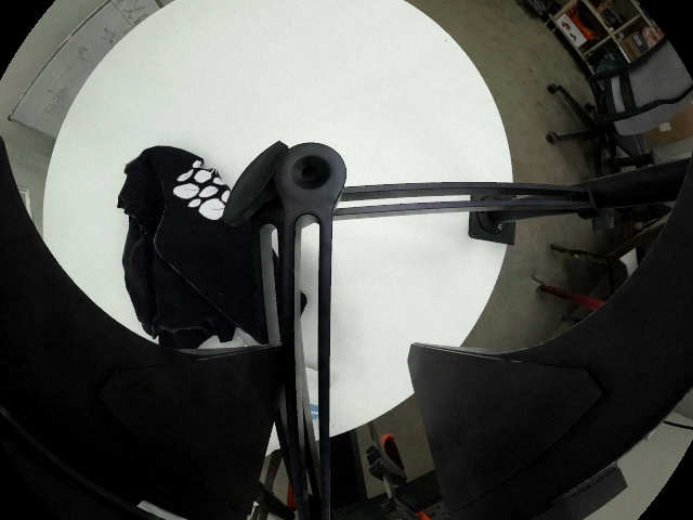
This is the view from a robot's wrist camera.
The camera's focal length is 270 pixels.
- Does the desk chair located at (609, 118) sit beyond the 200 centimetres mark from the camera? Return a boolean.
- False
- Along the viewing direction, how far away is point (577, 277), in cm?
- Point (577, 277) sits about 113 centimetres away.
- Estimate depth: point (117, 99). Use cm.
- Depth: 30 centimetres.
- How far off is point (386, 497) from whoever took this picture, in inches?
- 10 inches from the camera.
